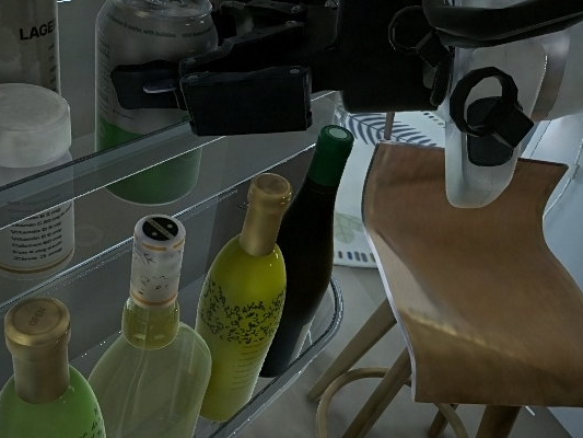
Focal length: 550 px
Could you tell me how far apart the point at (421,233) and the yellow bottle at (240,294) really are? A rough figure will do.
=> 0.58 m.
Compare the depth of the light green bottle at (25,413) and the yellow bottle at (240,294); which is closer to the camera?
=> The light green bottle.
Find the distance between the brown stool at (524,333) and the camera. A rough figure will do.
=> 0.79 m.
Can you estimate how far the point at (579,205) is from the light green bottle at (25,413)? A rough figure will do.
=> 1.34 m.
The point at (224,11) is less than 0.5 m from camera, true? True or false?
=> True.
Now determine: the point at (421,233) or the point at (105,44), which is farther from the camera?
=> The point at (421,233).
What depth does the camera see the point at (194,94) at? A rough figure will do.
=> 0.25 m.
